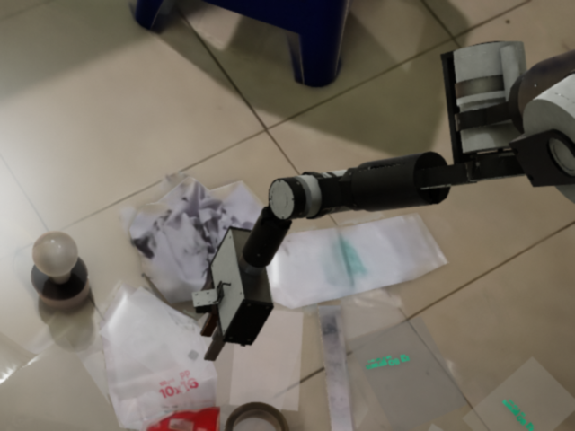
From the viewpoint of this photo, the brown tape roll at (269, 414) is 1.78 m away.
The image puts the translucent ruler at (337, 392) at a depth of 1.84 m.
From where the picture was taken, the spot at (331, 265) is about 1.93 m away.
The estimated depth of the spot at (281, 259) from the camera is 1.93 m.
